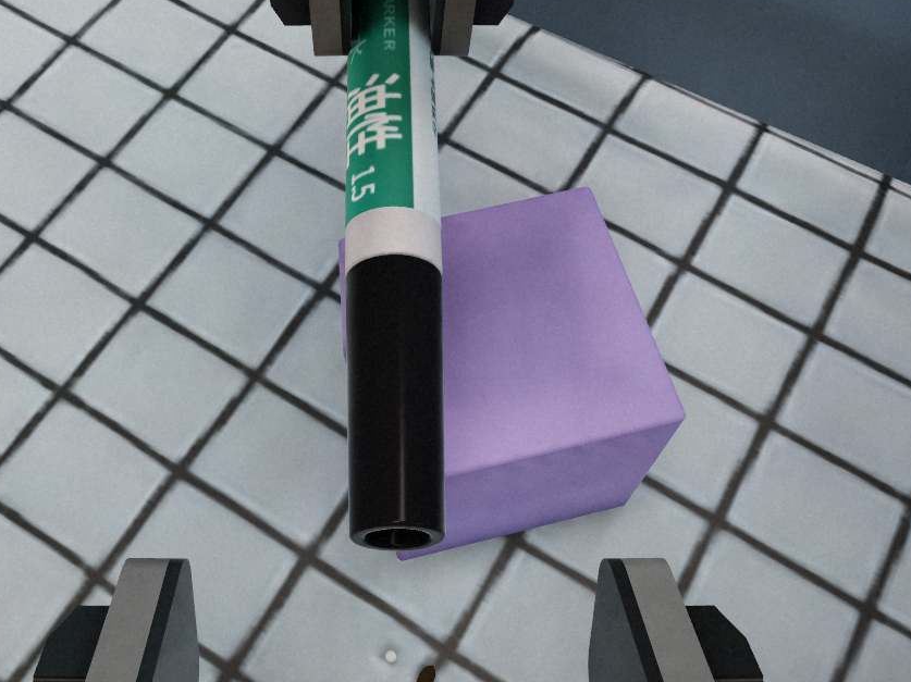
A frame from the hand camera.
whats the distance gripper tips -> the spot at pixel (x=62, y=40)
Use cm. Leave out the unit.
=> 33.5
How far ahead, along the approach direction, is the spot at pixel (x=421, y=310) from the gripper fingers, in cm? Leave out the unit.
=> 4.6
Determine the left-right offset of the spot at pixel (x=421, y=310) from the fingertips. Use cm. Leave out the unit. Use signs: + is left.
=> -0.5
